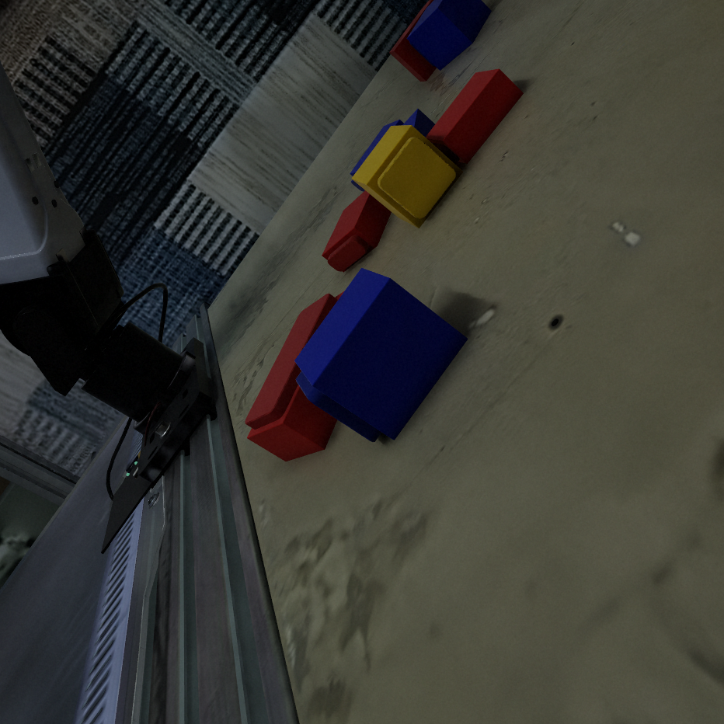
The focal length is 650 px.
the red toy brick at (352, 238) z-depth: 13in
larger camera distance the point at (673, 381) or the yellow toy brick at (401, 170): the yellow toy brick at (401, 170)
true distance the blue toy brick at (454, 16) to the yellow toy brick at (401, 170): 8in
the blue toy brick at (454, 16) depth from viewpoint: 16in
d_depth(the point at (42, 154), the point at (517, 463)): 11in
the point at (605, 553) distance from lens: 4in
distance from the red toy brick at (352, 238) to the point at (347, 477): 6in
